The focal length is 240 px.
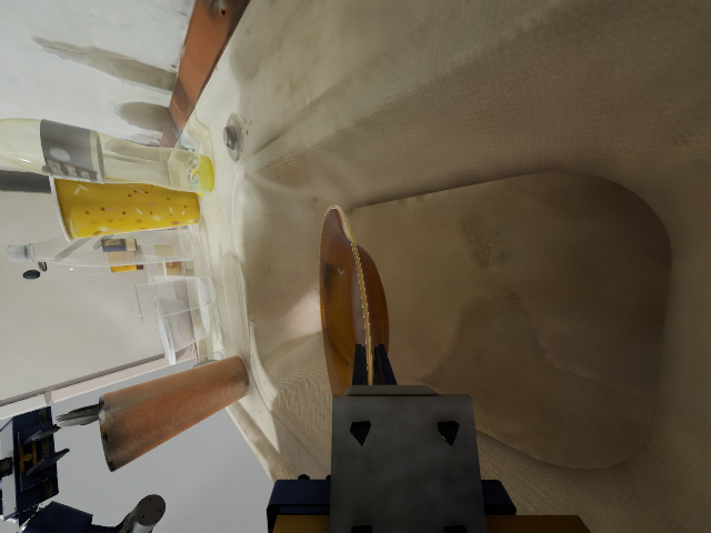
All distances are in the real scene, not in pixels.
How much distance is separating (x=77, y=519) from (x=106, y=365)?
1.413 feet

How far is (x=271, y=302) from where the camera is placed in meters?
0.37

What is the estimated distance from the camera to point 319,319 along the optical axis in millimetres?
388

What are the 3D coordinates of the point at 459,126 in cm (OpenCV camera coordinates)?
(6.5, -8.8, 15.2)

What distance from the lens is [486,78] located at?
116mm

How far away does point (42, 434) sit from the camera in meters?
0.40

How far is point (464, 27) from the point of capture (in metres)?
0.11

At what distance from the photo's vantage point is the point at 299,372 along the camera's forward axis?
0.37 meters

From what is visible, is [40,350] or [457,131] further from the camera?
[40,350]

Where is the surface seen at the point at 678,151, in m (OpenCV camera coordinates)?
(0.158, -0.056, 0.119)

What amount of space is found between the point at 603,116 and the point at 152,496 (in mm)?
977

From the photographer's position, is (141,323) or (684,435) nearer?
(684,435)

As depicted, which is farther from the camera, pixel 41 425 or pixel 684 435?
pixel 41 425

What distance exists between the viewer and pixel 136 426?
29.2cm

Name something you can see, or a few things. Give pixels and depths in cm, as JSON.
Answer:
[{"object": "clear cup", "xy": [153, 303], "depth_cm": 40.6}, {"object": "clear plastic bottle", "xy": [103, 151], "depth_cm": 29.2}, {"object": "metal sink stopper", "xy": [232, 143], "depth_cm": 29.1}]

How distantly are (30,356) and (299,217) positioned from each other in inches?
38.87

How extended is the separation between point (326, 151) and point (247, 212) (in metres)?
0.19

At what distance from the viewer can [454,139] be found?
0.17m
